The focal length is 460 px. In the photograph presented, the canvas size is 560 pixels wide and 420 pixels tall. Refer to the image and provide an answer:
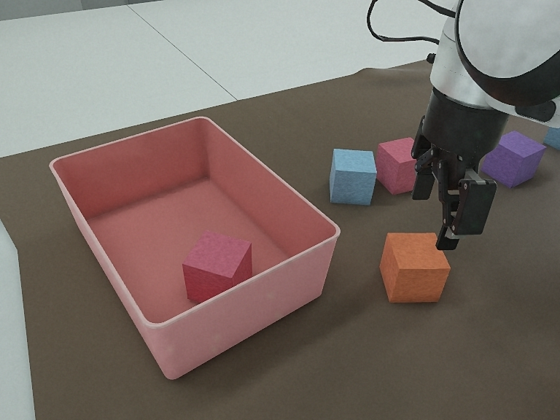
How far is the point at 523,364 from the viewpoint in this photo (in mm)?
517

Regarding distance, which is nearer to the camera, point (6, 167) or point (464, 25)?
point (464, 25)

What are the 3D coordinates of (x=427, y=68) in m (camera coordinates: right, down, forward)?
(0.364, -0.348, 1.142)

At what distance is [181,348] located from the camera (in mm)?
457

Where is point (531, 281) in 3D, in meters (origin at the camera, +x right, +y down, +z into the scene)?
(0.333, 0.095, 0.612)

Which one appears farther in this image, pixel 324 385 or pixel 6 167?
pixel 6 167

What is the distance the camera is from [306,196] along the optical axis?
0.737 meters

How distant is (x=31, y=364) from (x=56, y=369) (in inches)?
1.12

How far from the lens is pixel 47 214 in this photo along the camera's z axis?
2.252 feet

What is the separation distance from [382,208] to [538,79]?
0.464 meters

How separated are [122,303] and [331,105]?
61.3cm

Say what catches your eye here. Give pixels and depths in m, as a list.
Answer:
- orange block (401, 274): 0.544 m
- pink bin (181, 163): 0.725 m
- blue block (354, 172): 0.686 m
- purple block (513, 170): 0.752 m

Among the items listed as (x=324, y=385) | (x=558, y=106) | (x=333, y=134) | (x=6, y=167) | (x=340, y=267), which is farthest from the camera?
(x=333, y=134)

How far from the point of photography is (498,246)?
66.1 cm

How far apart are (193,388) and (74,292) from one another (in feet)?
0.679

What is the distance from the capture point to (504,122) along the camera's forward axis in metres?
0.432

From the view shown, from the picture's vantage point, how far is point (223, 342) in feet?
1.649

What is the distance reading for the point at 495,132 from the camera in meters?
0.430
